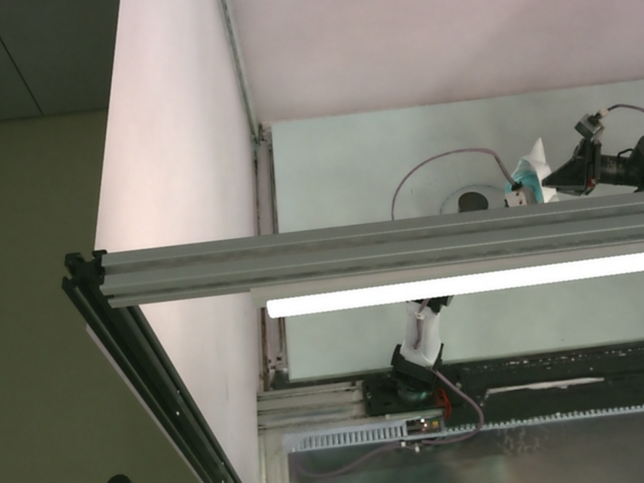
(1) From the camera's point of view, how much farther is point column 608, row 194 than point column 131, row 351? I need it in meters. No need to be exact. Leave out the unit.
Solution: 1.1
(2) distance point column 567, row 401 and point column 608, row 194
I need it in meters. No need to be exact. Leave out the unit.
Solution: 0.5
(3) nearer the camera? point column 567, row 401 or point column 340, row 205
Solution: point column 567, row 401
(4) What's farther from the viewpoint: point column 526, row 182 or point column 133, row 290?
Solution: point column 526, row 182
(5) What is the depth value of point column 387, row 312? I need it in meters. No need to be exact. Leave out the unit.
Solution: 1.6
